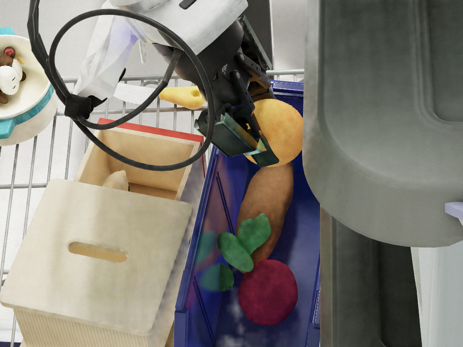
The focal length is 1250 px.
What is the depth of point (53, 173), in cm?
232.7
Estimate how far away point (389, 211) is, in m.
0.645
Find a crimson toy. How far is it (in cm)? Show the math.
Pixel: (273, 295)
Opposite edges: (241, 222), (279, 322)
Size in the image = √((279 − 241)² + (322 − 222)²) = 107 px
Real size ≈ 10.7 cm
Distance from the camera = focal length × real size ÷ size in the image = 1250 × 10.7 ÷ 107 = 125.0 cm
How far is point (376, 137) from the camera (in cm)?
65.2
